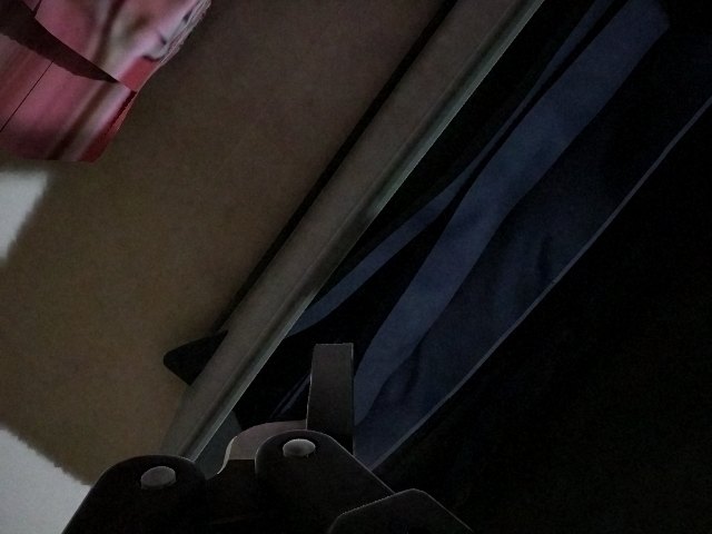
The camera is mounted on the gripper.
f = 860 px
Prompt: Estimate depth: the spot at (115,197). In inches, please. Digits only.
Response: 14.3

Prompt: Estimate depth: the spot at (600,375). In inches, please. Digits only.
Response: 14.4

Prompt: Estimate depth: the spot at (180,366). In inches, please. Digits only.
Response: 13.8

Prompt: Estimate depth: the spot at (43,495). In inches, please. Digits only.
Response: 16.3

